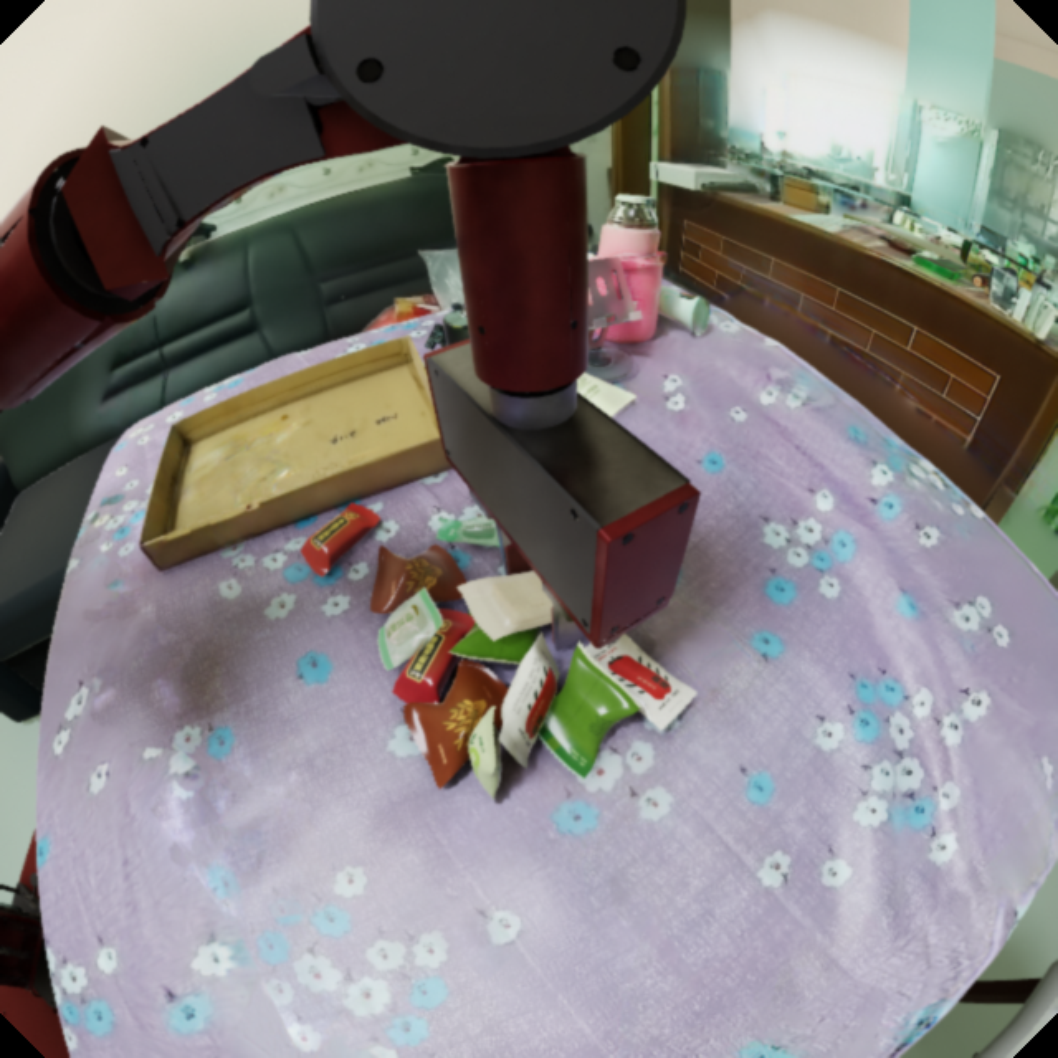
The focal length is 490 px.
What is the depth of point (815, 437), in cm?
42.5
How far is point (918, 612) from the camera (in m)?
0.28
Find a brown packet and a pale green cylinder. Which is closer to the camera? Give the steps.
Brown packet: pixel (415, 572), depth: about 32.3 cm
Pale green cylinder: pixel (681, 308), depth: about 56.6 cm
Comparison: 32.3 < 56.6
Closer to the camera: brown packet
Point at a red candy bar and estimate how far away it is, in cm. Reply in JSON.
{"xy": [323, 557], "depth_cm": 35.5}
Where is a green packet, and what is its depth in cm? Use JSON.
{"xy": [579, 733], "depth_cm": 25.8}
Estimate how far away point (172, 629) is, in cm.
31.9
